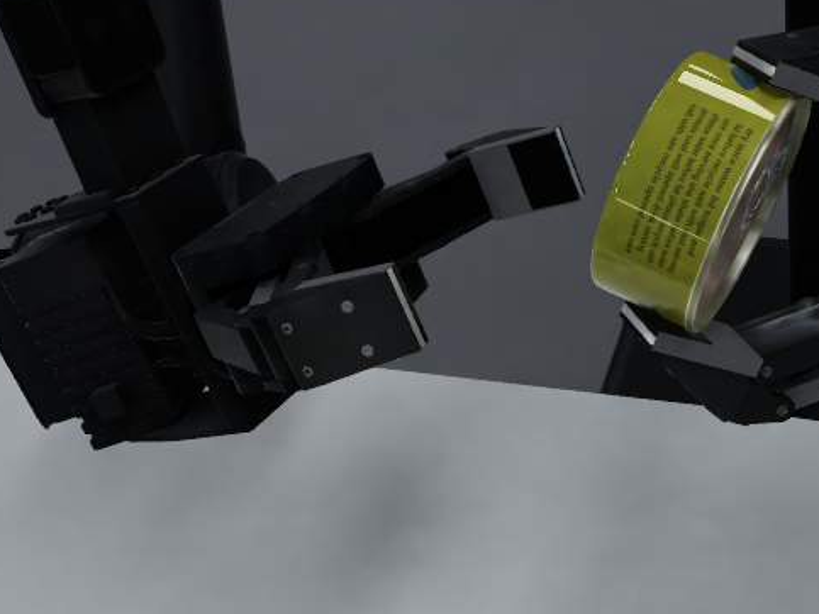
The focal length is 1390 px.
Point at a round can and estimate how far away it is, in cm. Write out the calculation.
Position in the image: (667, 229)
Opposite edges: (640, 306), (750, 74)
Size in pixels = √((750 - 640)² + (306 - 74)²) = 257 px
Actual size ≈ 7.0 cm
Distance from the camera = focal length · actual size / size in pixels = 1390 · 7.0 / 257 = 37.9 cm
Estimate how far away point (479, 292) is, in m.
1.934
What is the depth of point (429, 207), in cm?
50.0
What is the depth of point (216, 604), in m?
0.710
